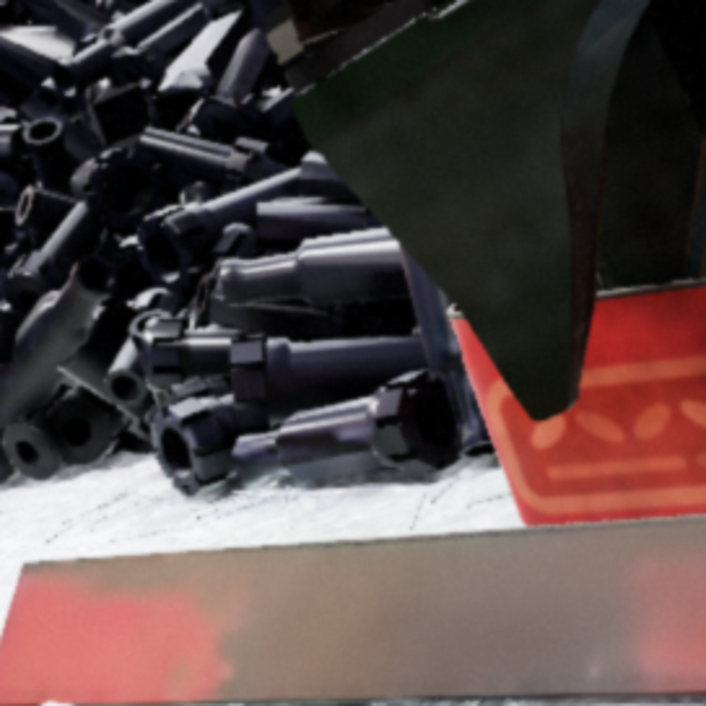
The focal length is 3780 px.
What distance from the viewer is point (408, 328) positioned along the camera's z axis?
3.312 feet

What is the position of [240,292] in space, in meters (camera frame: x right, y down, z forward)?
(-0.029, -0.016, 0.969)

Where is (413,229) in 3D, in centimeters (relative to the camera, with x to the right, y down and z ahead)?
(1.2, -2.5, 76.1)

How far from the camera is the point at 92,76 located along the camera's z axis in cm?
119.2

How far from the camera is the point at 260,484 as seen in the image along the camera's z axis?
3.176 feet

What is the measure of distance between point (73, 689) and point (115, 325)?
0.803 feet

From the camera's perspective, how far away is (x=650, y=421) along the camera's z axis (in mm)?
787

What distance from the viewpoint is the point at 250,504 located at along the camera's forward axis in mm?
944

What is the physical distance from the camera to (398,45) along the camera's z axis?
733 mm

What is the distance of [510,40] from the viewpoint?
0.715 m

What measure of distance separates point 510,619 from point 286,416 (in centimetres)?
25.1

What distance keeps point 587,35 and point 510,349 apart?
8.4cm

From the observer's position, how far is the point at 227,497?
0.968 meters

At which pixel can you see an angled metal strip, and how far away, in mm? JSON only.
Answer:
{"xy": [481, 593], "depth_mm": 731}
